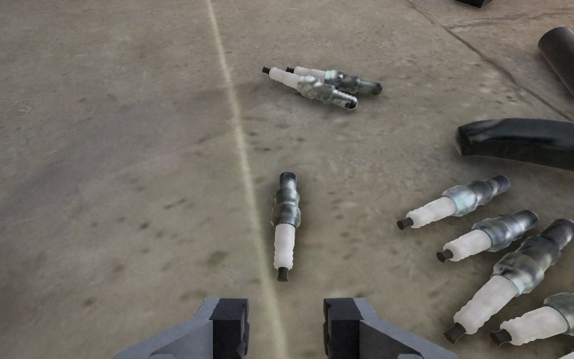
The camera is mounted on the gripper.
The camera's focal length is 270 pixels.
- Depth estimate for pixel [406, 350], please. (Unit: centimetres)
- 6.5 centimeters
- How far away from the viewer does pixel [537, 160] sit? (Unit: centimetres)
- 17.5 centimeters
- Could you estimate how far the spark plug near [287, 216] is from the camera? (Unit: centimetres)
- 15.0 centimeters
- what is distance between the spark plug near [287, 216] and pixel [537, 160]
(Unit: centimetres)
- 16.6 centimeters
